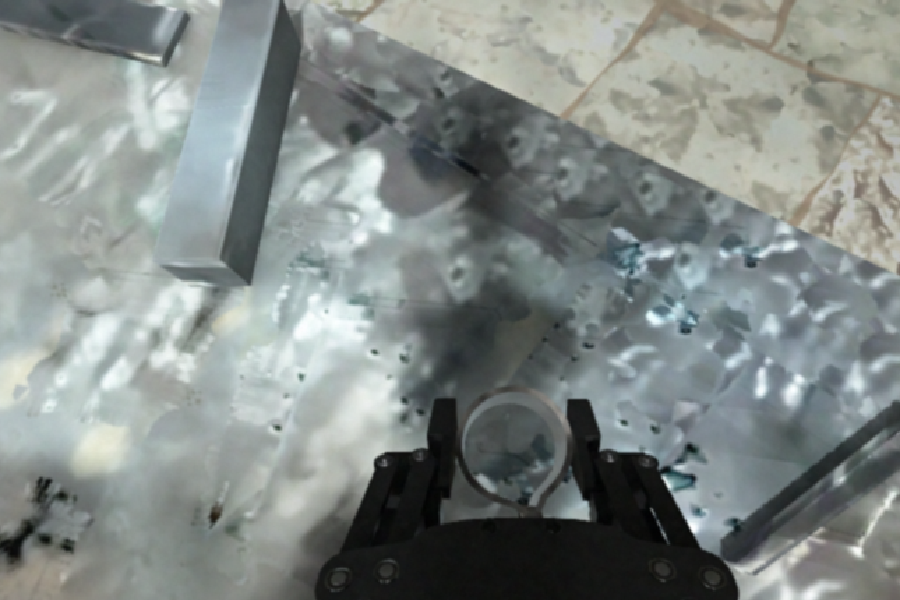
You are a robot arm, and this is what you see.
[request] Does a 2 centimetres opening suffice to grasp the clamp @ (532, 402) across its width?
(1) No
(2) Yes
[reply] 1
